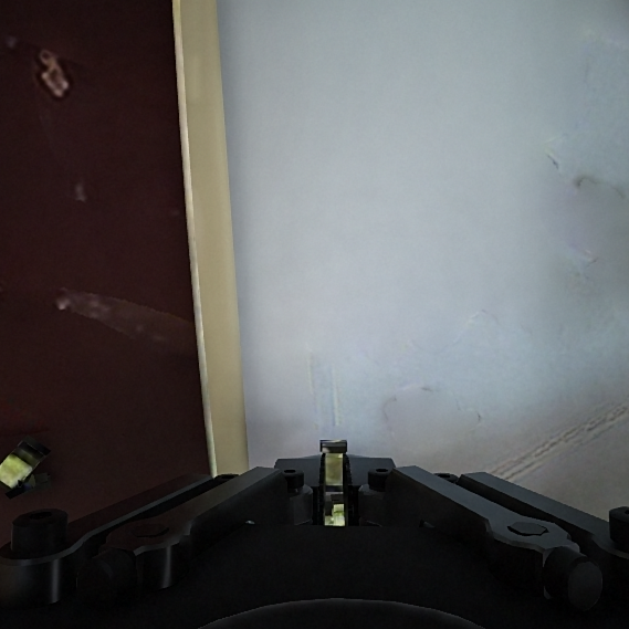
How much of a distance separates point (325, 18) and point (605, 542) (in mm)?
168

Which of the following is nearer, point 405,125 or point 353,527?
point 353,527

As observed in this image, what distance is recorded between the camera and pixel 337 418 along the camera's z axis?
0.641 ft

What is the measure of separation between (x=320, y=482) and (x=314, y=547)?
0.135 feet

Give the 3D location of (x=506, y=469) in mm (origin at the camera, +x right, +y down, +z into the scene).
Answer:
(73, 58, 201)

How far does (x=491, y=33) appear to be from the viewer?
17.4 centimetres

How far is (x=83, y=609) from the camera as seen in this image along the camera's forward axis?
66 millimetres

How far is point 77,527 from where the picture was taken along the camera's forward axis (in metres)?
0.08

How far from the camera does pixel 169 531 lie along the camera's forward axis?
7.5 cm

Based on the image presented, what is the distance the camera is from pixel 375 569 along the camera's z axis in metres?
0.08

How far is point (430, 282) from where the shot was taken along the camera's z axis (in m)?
0.19

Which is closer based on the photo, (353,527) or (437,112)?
(353,527)

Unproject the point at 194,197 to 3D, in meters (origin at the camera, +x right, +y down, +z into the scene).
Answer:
(-0.030, -0.030, 0.133)

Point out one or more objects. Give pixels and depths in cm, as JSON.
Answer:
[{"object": "electronic component", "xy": [29, 457], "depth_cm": 18.9}]

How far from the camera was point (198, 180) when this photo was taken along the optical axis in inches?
5.43

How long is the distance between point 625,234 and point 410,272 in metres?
0.08

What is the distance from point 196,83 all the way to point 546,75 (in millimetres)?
121

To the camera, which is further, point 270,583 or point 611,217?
point 611,217
